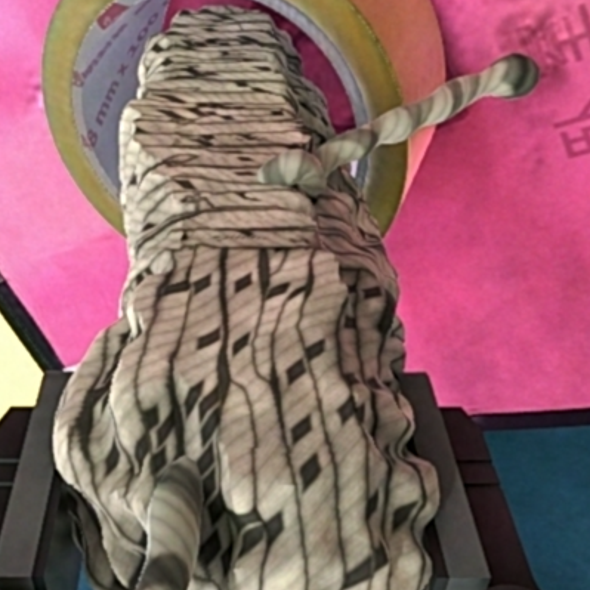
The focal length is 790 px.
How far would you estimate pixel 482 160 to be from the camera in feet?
0.774

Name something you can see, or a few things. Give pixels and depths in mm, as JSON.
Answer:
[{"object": "rope", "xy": [213, 494], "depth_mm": 97}]

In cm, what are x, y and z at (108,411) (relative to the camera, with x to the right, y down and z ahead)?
(-2.6, 1.6, 10.7)

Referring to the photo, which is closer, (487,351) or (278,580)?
(278,580)

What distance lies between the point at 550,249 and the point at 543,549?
0.490 feet

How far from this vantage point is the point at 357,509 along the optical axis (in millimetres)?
96

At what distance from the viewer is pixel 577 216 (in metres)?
0.238

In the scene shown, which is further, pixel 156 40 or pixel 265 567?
pixel 156 40

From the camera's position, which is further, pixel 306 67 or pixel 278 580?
pixel 306 67

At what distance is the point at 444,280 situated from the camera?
266mm

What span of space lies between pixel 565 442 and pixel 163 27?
202mm

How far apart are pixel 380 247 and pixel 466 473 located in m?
0.043

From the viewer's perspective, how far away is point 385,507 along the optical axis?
0.326ft

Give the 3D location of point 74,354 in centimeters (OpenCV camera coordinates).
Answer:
(-10.1, 2.7, 35.3)

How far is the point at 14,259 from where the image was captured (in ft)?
1.074

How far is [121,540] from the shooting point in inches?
3.97

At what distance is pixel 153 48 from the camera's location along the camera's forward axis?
191 millimetres

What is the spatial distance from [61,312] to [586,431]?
8.40 inches
